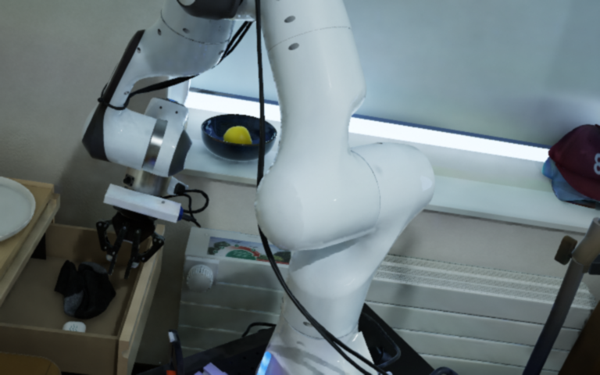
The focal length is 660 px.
Input: How far is the point at (30, 64) from the point at (396, 98) in m? Leave out the unit.
Output: 0.95
Input: How far is the point at (560, 349) from the point at (357, 293) in m? Leave out the unit.
Output: 1.09
Input: How far is the point at (202, 156) from the point at (369, 15) in m? Leave out the unit.
Output: 0.58
